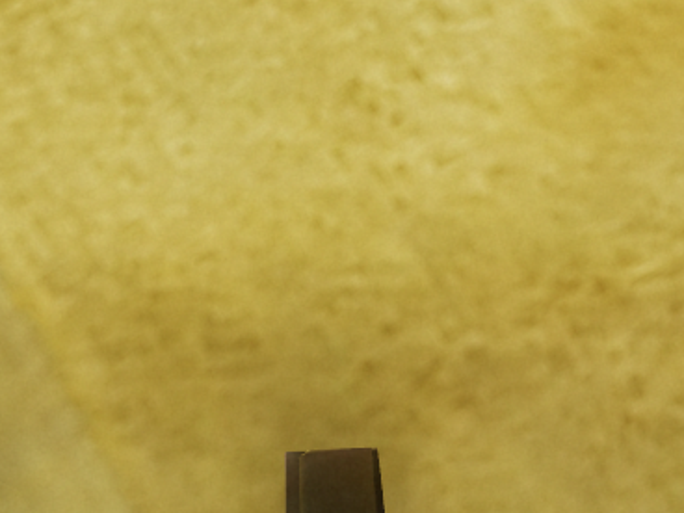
Please tell me the depth of the point at (631, 415) as seen from the camera. Report lengths in centimeters. Format: JSON -> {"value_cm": 20.3}
From where this photo was taken, how far away is the point at (209, 374), in centimeters? Format: JSON -> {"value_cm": 19.5}
how far the point at (209, 374) from the point at (580, 365)
Report lengths in centimeters. Format: JSON -> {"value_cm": 3.7}
Range to the point at (683, 36), in centimeters? Format: JSON -> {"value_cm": 19.7}
What is the true 3D distance from the point at (580, 419) to the point at (677, 138), in centimeters? Format: JSON -> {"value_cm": 2.9}
